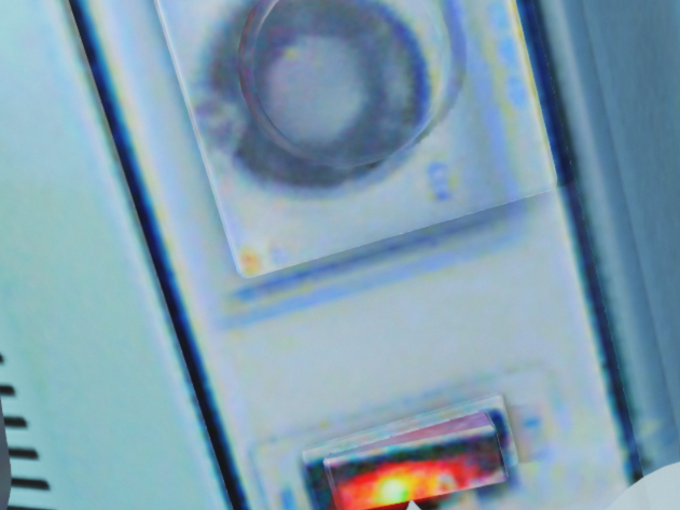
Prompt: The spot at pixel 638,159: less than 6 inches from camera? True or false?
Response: false

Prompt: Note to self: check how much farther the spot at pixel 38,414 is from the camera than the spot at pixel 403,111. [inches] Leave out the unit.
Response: 1.6

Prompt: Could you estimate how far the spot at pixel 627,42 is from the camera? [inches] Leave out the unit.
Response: 8.0

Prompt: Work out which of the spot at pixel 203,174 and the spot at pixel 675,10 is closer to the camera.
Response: spot at pixel 203,174

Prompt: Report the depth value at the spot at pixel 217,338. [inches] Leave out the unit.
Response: 7.7

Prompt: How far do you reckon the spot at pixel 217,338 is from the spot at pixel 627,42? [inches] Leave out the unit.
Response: 3.1

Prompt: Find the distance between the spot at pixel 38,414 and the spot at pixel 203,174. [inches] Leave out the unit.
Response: 2.4

